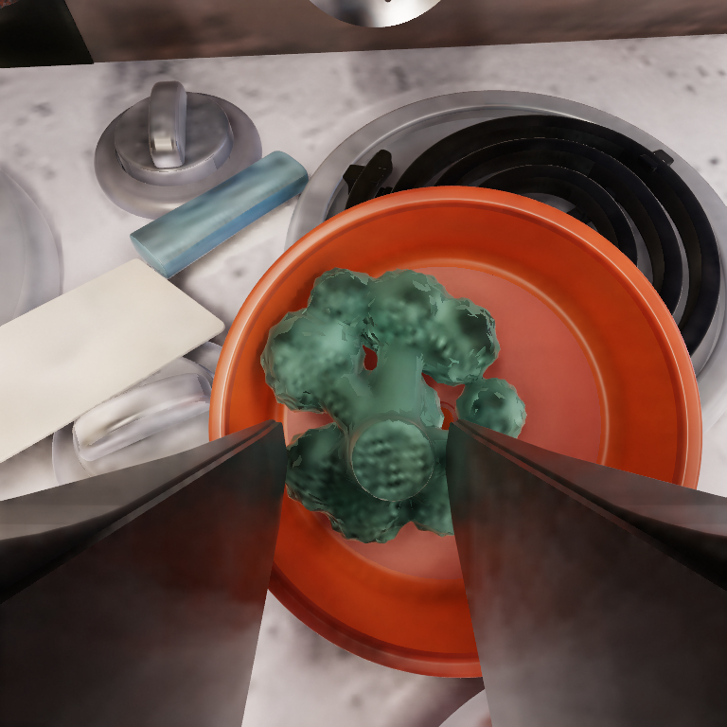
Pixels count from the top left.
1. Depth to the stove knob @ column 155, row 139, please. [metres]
0.168
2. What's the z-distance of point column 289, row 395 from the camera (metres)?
0.113
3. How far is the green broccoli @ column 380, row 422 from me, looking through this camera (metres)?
0.098
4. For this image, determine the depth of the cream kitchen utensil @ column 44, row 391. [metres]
0.136
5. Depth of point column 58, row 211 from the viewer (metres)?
0.179
